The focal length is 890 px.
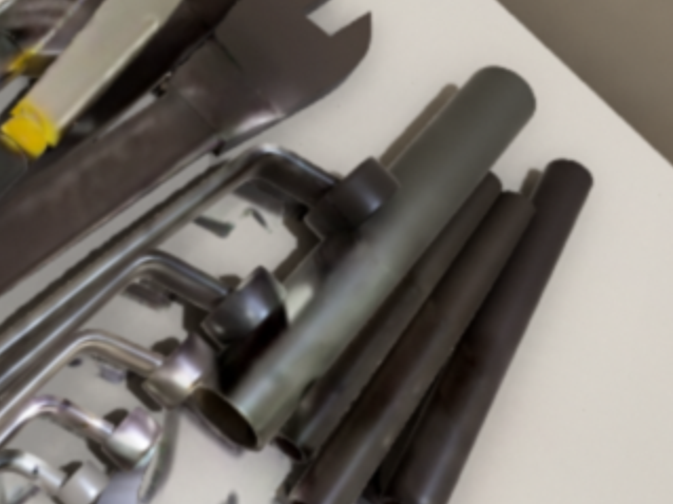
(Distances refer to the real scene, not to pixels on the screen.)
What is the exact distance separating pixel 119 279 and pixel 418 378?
0.09 m

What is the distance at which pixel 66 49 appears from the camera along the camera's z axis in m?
0.26

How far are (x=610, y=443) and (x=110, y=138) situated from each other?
188mm

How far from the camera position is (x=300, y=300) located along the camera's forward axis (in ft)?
0.84

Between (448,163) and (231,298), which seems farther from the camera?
(448,163)

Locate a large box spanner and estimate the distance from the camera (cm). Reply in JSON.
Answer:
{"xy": [465, 133], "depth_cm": 30.0}

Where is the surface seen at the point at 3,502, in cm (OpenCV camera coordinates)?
(-8.6, 6.5, 22.8)

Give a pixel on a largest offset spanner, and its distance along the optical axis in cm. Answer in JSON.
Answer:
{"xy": [366, 190], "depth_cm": 27.2}

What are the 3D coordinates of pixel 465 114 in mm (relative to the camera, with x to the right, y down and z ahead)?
(42, -46, 305)

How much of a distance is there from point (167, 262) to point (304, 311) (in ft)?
0.13

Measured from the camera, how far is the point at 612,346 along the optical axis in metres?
0.33

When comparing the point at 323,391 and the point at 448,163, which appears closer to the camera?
the point at 323,391

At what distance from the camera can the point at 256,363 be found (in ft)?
0.79

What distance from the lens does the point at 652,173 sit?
1.196ft

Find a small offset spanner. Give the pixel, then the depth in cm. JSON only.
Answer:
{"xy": [142, 427], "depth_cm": 23.3}

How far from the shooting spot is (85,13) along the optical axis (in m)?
0.27

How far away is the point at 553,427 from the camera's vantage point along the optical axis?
0.30 m

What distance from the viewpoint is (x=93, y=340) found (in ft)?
0.77

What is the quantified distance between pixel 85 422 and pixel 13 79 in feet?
0.35
